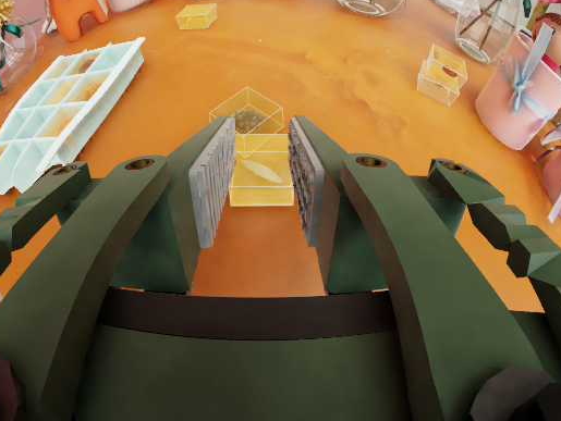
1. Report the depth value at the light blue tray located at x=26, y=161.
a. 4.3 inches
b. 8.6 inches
a
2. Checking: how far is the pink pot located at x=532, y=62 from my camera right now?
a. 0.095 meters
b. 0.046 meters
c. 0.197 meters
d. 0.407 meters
a
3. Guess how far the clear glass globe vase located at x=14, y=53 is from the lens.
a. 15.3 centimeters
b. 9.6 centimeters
a
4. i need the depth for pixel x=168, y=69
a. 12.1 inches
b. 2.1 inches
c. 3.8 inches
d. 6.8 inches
d
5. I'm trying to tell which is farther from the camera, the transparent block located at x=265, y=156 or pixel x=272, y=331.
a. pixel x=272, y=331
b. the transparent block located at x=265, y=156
b
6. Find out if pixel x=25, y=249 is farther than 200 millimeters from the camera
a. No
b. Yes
a
